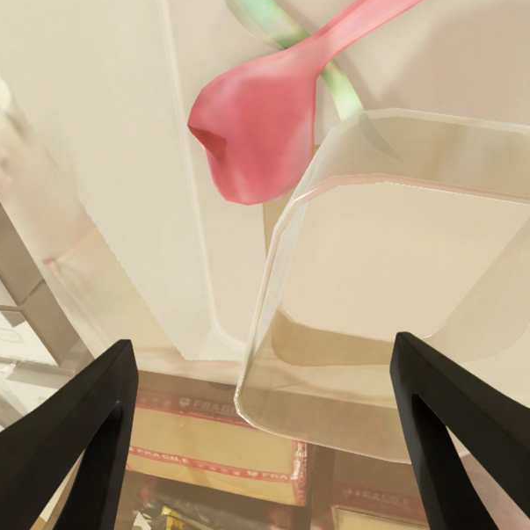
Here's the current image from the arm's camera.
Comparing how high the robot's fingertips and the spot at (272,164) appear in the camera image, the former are lower.
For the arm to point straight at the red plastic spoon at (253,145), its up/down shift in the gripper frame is 4.2 cm up.
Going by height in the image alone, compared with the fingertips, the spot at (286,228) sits higher.
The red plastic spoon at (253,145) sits 5.8 cm from the gripper's fingertips.
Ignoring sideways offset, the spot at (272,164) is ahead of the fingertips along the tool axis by 4.0 cm.
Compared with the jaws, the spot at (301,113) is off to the right.
